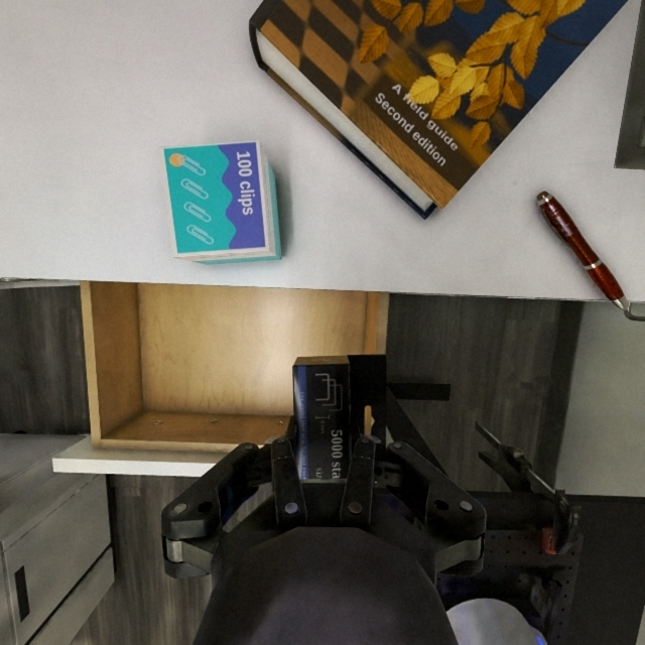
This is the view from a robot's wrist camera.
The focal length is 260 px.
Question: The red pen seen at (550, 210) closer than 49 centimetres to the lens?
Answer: yes

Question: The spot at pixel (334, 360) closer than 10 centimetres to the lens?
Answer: no

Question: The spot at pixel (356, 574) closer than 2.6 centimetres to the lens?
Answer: no

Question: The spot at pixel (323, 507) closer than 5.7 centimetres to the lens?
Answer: no

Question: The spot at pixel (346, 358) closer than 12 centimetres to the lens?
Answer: no

